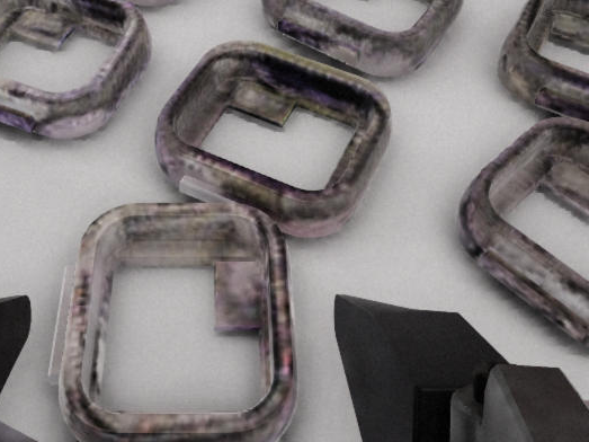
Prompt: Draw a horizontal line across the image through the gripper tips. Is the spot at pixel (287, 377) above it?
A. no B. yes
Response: A

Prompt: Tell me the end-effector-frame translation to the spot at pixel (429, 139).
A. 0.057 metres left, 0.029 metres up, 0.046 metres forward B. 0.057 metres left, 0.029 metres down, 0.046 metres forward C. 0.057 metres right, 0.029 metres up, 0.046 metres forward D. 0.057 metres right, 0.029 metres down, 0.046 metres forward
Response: C

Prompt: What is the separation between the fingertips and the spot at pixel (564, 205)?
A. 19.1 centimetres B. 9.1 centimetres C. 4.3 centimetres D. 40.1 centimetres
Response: B

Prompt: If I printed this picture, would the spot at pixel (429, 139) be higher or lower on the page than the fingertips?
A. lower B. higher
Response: B

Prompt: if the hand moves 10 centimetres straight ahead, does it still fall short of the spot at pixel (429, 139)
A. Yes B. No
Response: B

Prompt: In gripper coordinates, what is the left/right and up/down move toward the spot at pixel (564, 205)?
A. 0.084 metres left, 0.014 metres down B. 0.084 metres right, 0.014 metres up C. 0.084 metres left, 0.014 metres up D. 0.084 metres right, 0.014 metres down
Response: B

